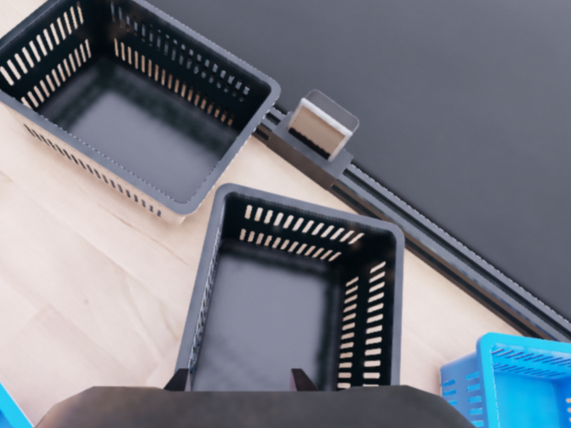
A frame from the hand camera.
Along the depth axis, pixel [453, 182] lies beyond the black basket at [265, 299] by 7.5 cm.
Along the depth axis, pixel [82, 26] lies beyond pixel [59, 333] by 5.1 cm.
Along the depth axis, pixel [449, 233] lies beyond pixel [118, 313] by 8.4 cm.
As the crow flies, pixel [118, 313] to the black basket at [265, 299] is 9.6 cm.
